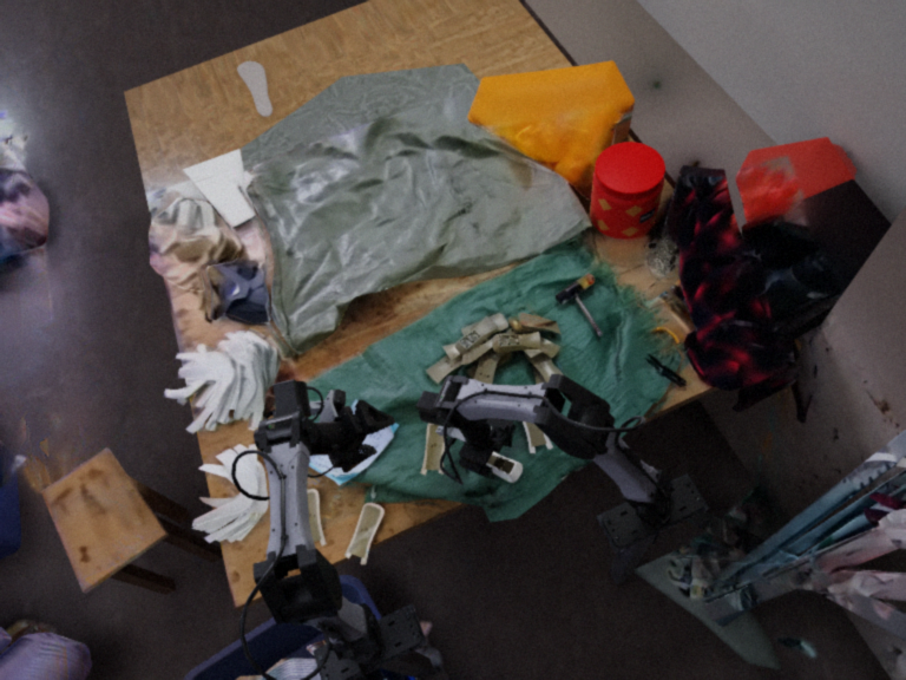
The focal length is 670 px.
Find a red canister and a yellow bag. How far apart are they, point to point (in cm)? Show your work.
Red canister: pixel (630, 163), depth: about 160.1 cm
Yellow bag: pixel (524, 117), depth: about 175.2 cm
Difference across the image: about 28.6 cm
Depth difference = 175.2 - 160.1 = 15.1 cm
Total distance = sqrt(difference across the image^2 + depth difference^2) = sqrt(28.6^2 + 15.1^2) = 32.3 cm
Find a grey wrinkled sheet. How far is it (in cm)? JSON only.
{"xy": [386, 144], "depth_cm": 196.2}
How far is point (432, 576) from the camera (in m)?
2.048
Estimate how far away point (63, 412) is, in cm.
248.9
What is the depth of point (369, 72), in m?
2.136
